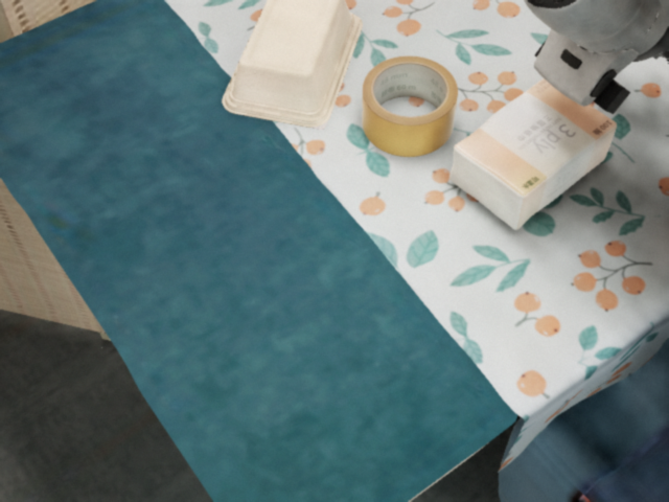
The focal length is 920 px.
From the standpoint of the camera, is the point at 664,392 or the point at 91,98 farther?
the point at 664,392

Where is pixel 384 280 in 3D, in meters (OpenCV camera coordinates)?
(0.047, 0.028, 0.872)

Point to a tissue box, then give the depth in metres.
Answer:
[549, 152], 0.883 metres

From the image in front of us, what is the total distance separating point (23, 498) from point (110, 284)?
2.655 feet

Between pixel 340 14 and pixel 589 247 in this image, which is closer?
pixel 589 247

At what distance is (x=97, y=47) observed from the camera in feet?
3.48

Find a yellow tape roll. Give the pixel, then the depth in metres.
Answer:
(408, 82), 0.989 metres

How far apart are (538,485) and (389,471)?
0.52m

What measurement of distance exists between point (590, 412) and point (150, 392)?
66.7 centimetres

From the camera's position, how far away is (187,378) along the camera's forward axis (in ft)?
2.67

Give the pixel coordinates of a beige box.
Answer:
(278, 58)

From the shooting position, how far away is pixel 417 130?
92.4cm

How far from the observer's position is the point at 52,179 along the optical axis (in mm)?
948

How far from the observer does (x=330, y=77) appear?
1.01 meters

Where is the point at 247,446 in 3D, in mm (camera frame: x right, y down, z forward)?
(-74, 165, 778)

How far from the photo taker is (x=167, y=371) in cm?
81.9

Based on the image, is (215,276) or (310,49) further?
(310,49)

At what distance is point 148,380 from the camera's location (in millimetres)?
815

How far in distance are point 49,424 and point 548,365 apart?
1058 mm

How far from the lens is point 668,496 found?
1.17 m
